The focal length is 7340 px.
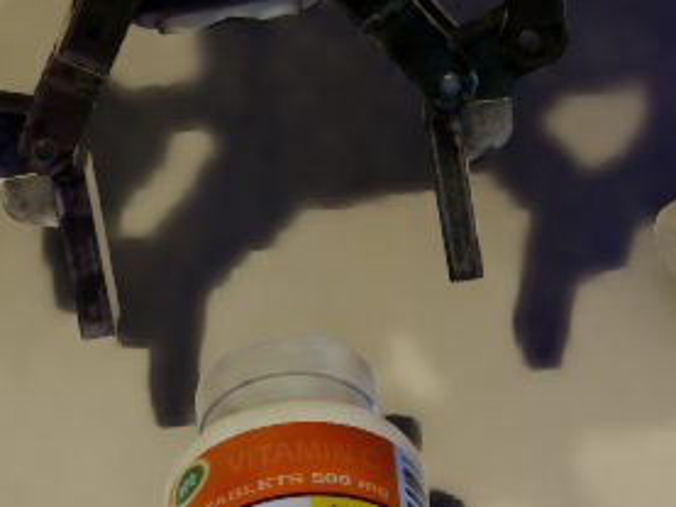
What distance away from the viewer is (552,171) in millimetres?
1645

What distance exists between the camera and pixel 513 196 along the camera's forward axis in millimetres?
1642

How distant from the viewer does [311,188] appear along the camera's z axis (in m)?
1.65

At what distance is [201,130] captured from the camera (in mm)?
1669

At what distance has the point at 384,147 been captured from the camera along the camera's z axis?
1657 millimetres

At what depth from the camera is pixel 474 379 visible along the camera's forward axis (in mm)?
1610

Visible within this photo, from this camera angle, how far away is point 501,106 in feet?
5.09

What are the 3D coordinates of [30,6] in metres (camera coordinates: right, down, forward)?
(-0.071, -0.057, 1.702)

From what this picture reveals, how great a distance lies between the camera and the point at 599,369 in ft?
5.27

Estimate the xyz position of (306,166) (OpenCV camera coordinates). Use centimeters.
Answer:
(-0.7, -2.0, 165.7)

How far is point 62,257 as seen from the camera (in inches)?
64.98

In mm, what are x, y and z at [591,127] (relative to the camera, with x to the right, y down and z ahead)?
(57, -28, 1652)
